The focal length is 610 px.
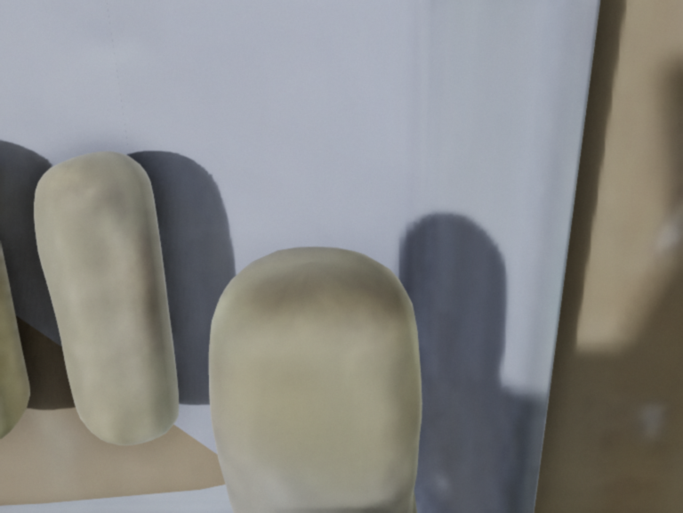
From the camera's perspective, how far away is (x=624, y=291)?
14.5cm

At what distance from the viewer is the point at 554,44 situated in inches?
3.78

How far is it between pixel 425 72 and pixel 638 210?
0.195 ft

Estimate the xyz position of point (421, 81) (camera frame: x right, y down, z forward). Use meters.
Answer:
(0.016, -0.035, 0.123)

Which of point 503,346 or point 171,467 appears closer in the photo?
point 503,346

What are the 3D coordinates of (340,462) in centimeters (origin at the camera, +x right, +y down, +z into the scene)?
(0.0, 2.5, 7.4)

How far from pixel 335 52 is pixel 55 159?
6.4cm

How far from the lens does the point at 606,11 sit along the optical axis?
0.124 m

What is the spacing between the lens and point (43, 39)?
4.77 inches

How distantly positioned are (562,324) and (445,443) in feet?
0.132

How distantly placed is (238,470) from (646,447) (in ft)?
0.420

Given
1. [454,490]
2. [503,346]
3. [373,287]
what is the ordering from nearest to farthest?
1. [373,287]
2. [503,346]
3. [454,490]

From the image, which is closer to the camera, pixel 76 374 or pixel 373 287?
pixel 373 287

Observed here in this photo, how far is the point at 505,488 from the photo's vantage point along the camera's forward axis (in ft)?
0.424

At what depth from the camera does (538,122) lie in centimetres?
10.1

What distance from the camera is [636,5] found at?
123 mm

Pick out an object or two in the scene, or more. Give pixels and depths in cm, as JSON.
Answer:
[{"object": "dough roll", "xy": [298, 337], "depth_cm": 6.8}]

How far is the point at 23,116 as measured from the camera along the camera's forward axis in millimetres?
127
